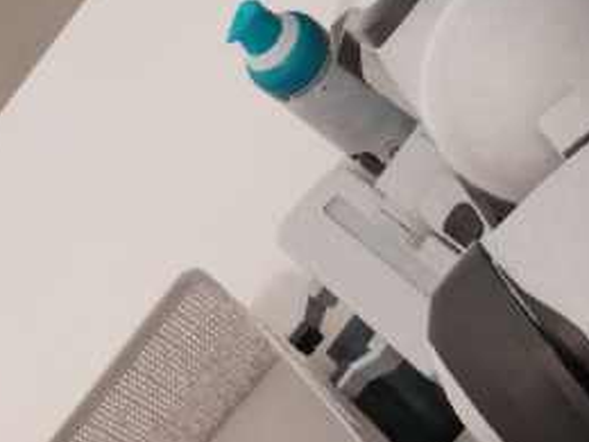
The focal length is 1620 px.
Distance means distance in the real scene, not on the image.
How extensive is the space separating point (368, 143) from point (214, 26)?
1.066ft

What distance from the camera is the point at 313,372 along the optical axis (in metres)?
1.130

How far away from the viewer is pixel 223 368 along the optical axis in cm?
123.9

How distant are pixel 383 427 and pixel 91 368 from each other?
331mm

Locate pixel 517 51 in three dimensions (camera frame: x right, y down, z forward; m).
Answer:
(0.086, -0.066, 0.630)

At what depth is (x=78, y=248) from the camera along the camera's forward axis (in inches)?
58.33

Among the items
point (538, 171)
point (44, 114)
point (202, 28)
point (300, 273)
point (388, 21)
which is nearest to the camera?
point (538, 171)

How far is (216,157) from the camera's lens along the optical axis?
141.6 cm

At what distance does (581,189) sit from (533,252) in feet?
0.095

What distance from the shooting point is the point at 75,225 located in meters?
1.499

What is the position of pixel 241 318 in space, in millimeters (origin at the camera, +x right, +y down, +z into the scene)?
(-40, 73, 1221)

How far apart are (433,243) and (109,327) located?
449 mm

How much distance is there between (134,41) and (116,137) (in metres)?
0.109

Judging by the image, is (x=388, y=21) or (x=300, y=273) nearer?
(x=388, y=21)

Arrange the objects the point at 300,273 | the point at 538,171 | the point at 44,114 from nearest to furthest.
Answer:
the point at 538,171 → the point at 300,273 → the point at 44,114

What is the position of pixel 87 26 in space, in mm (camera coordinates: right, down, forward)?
(-211, -199, 1637)

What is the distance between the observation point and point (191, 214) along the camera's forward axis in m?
1.403

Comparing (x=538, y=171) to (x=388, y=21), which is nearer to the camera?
(x=538, y=171)

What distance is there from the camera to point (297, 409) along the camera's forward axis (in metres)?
1.219

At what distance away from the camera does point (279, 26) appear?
3.807 feet

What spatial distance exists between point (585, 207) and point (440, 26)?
0.138 meters

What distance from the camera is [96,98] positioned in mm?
1570
